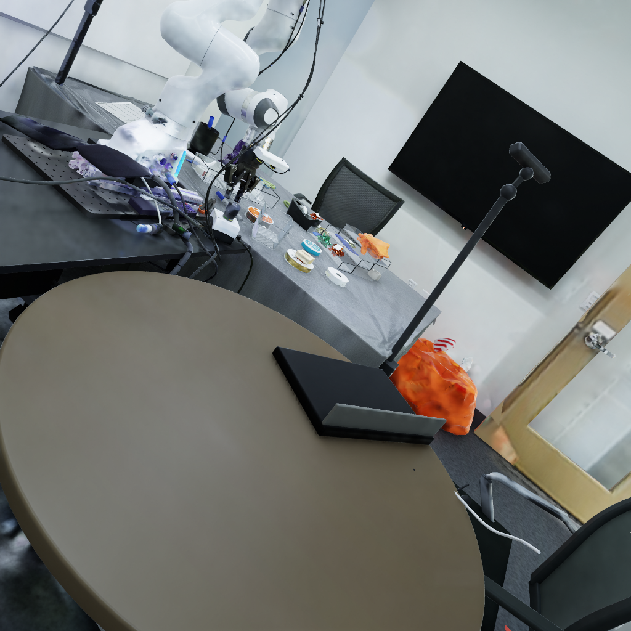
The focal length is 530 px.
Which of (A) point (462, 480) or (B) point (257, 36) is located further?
(A) point (462, 480)

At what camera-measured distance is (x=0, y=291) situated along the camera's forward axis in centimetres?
105.2

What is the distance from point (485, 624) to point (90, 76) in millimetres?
2171

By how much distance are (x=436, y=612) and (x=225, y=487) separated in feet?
1.230

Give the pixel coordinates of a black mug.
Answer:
[201, 137]

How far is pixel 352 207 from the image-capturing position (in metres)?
3.091

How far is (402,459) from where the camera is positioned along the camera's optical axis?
3.678ft

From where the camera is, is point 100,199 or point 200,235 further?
point 200,235

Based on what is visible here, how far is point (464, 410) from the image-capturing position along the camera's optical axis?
2.975 meters

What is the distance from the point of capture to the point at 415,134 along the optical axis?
3.266 meters

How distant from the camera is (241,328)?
1181 millimetres

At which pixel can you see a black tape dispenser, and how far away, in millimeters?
(302,217), 2092 millimeters

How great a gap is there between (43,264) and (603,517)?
58.43 inches

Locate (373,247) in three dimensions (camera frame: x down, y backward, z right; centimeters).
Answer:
(-25.6, -200.7, 21.9)

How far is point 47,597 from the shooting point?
119.3cm

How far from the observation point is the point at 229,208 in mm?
1453

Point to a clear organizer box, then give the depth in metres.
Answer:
(370, 273), 2.017 metres

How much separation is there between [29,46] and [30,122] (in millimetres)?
689

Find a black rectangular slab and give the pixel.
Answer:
(357,400)

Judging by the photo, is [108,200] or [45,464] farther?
[108,200]

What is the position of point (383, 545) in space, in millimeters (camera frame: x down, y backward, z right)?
(371, -862, 110)
